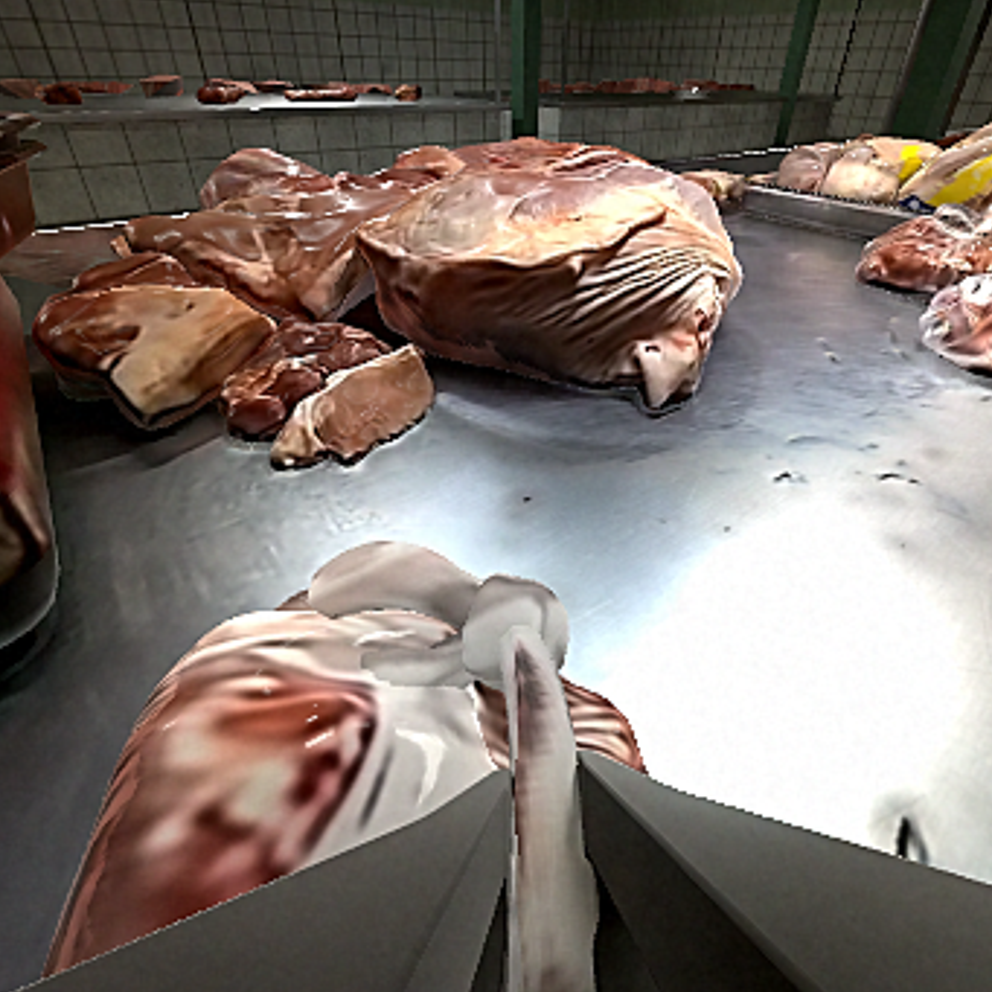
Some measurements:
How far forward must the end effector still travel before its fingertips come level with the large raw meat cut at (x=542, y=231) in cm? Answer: 27.7 centimeters
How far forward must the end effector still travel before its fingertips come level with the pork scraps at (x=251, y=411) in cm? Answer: 25.5 centimeters
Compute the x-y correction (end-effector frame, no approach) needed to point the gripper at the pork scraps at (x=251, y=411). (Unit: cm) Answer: 17.2 centimeters left; 8.0 centimeters up
